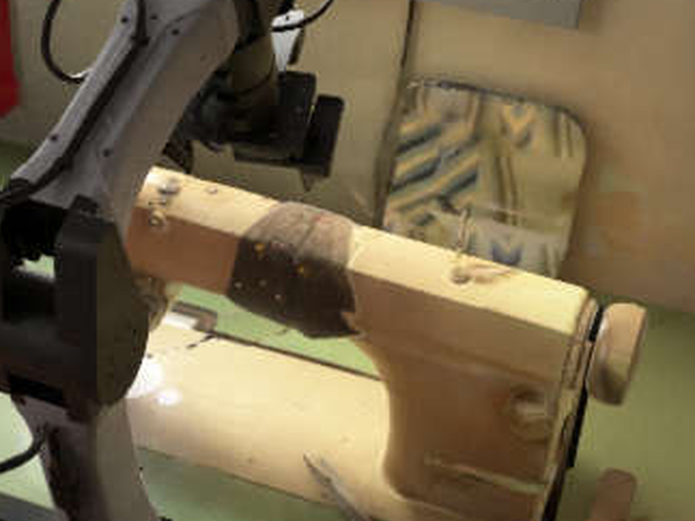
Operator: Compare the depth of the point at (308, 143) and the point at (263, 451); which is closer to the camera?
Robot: The point at (308, 143).
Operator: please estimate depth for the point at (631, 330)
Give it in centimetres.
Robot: 115.9 cm.
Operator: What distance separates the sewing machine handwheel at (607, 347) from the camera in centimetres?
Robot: 115.7 cm.
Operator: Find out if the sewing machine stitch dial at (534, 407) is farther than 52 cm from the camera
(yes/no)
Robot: Yes.
